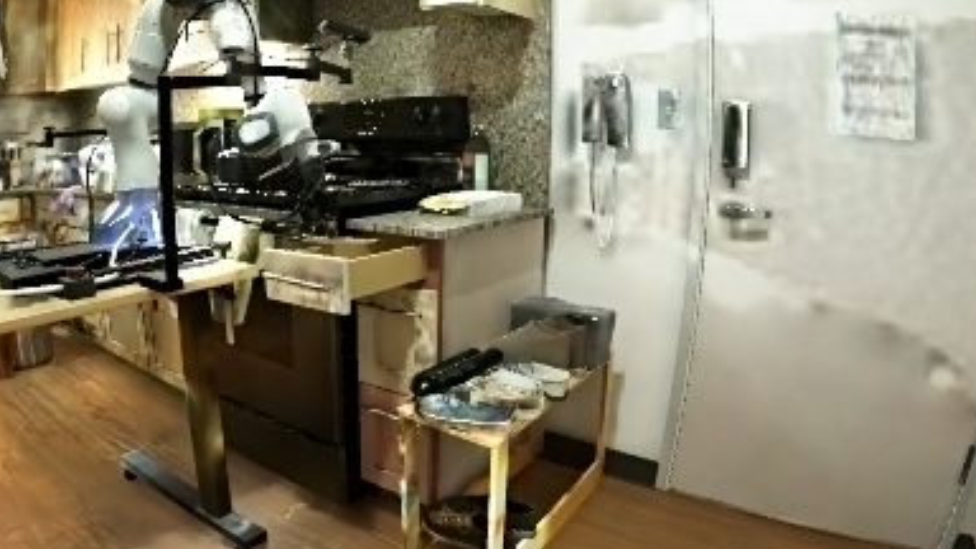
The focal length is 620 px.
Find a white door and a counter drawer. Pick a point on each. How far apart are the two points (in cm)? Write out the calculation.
White door: at (918, 212), depth ≈ 120.3 cm
Counter drawer: at (306, 280), depth ≈ 129.0 cm
Difference in the image plane ≈ 152.8 cm
Depth difference = 129.0 − 120.3 = 8.7 cm
Total distance = √(difference in the image plane² + depth difference²) = √(152.8² + 8.7²) = 153.0 cm
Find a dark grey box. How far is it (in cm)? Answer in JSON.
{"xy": [596, 329], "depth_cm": 160.1}
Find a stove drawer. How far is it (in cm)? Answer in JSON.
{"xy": [247, 440], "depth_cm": 193.7}
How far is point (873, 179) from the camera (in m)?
1.272
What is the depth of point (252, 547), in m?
1.494
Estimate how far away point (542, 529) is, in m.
1.530
